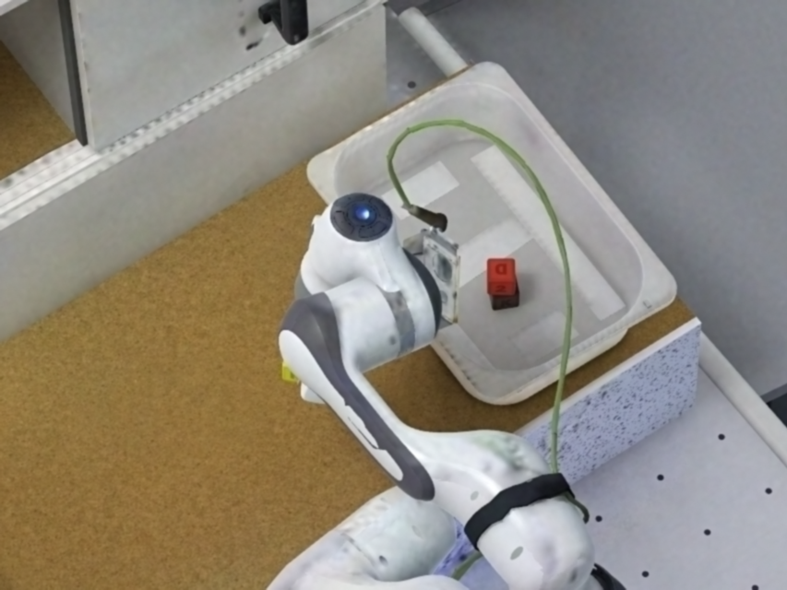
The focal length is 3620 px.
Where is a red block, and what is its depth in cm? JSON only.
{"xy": [502, 278], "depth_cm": 440.2}
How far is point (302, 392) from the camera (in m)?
4.031
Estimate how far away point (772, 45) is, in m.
4.916
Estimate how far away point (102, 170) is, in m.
4.291
